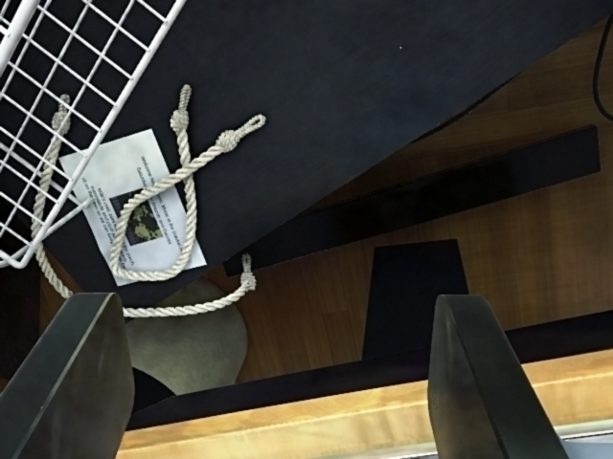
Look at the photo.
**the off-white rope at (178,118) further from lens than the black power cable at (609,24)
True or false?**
False

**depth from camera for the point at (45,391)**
65mm

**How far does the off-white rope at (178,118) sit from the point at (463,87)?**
307mm

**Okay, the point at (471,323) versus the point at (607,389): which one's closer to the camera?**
The point at (471,323)

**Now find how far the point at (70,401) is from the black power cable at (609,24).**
1097mm

